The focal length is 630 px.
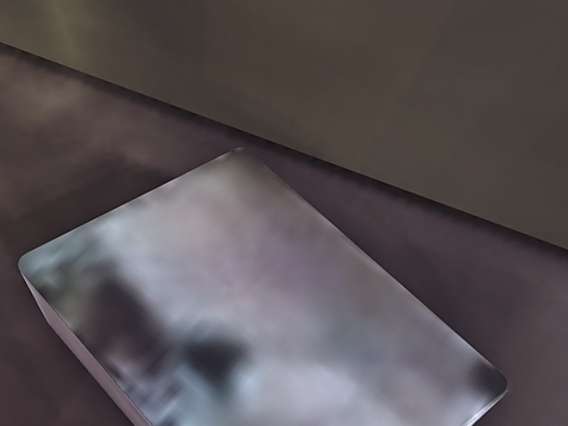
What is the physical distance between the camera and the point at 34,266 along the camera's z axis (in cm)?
15.8

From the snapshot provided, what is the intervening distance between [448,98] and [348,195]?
0.057 metres

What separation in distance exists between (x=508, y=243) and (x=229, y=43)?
111mm

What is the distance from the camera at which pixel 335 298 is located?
0.531ft

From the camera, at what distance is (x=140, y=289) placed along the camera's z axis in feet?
0.517

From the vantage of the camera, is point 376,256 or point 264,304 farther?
point 376,256

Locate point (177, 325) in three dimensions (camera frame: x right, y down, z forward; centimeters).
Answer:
(-2.7, 2.8, 15.4)

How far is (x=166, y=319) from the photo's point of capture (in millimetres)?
155

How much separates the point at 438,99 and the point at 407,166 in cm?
3.3

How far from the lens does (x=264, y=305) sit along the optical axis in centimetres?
15.9

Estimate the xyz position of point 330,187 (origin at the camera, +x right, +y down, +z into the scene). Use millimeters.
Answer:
(15, -9, 214)

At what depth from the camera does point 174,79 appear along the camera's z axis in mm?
201

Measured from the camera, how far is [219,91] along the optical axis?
0.198m

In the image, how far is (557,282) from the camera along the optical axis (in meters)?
0.206

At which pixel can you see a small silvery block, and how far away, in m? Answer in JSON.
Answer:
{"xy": [198, 362], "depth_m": 0.150}

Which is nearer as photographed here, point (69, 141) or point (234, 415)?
point (234, 415)

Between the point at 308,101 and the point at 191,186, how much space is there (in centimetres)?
4.3

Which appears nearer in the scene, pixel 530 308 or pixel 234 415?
pixel 234 415
